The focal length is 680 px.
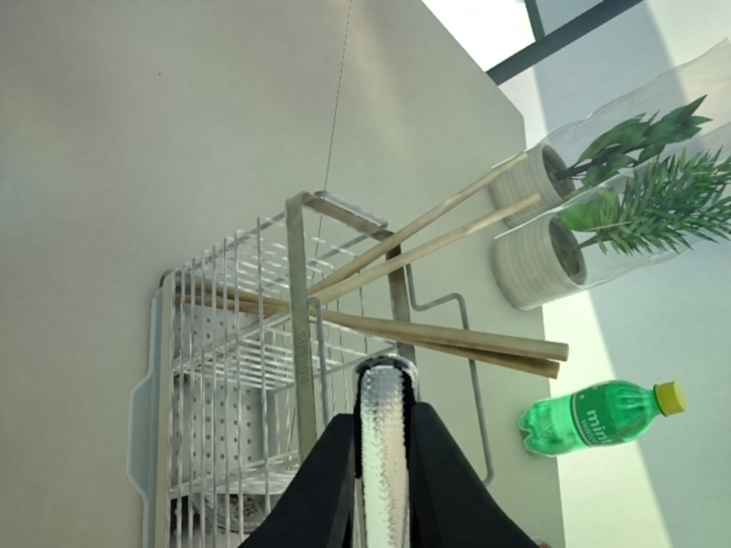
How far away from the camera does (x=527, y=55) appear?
149.6cm

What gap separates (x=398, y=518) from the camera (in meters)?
0.121

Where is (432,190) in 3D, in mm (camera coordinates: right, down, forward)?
(77, -96, 785)

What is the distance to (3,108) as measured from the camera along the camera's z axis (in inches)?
16.00

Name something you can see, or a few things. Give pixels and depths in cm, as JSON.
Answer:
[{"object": "potted plant", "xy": [658, 207], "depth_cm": 71.3}, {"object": "green bottle", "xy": [568, 420], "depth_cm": 69.6}, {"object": "wire basket", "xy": [199, 429], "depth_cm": 40.4}, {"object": "wooden chopstick", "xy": [392, 240], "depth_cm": 40.0}]

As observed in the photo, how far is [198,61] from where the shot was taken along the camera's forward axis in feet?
1.821

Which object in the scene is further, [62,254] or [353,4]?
[353,4]

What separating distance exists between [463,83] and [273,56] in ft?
1.338

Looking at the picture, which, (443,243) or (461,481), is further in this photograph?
(443,243)

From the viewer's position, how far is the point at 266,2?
66.2 centimetres

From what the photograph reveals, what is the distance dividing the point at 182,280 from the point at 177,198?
0.102 meters

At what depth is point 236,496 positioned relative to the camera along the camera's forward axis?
0.400m

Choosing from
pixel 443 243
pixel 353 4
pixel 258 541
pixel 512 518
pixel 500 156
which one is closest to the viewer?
pixel 258 541

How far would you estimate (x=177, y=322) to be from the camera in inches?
16.52

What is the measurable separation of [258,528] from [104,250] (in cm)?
38.4

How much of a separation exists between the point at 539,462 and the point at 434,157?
1.217ft

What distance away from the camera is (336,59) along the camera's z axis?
0.725 metres

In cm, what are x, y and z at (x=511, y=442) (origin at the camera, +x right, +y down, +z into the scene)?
(15.4, 17.8, 71.9)
